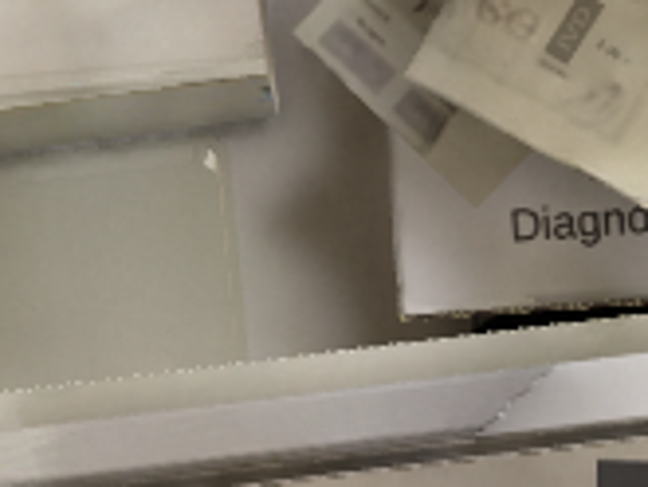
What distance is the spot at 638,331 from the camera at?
64 cm.
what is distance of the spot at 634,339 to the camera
64 cm.
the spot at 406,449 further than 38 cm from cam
Yes.
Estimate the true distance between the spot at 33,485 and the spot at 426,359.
11 cm.
